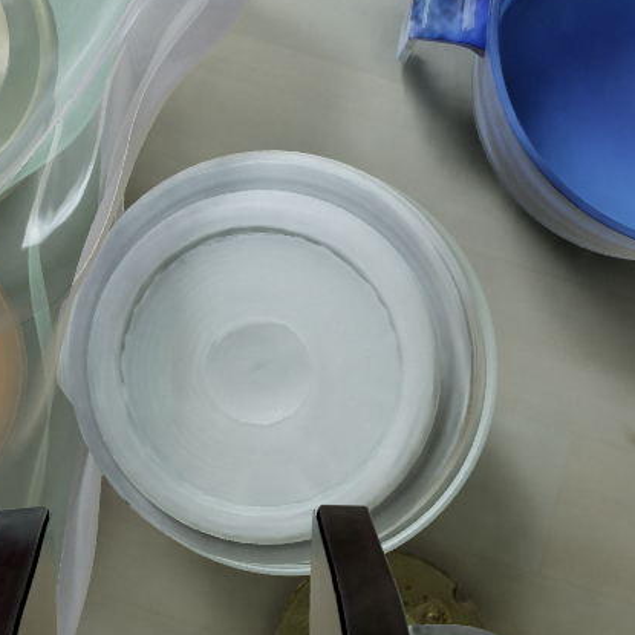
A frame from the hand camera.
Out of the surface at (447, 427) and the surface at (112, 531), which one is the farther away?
surface at (112, 531)
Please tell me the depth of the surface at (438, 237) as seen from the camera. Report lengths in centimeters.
28.7
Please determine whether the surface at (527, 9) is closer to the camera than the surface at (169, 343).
No
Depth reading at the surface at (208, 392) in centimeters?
27.8
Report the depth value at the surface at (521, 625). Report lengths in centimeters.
35.7
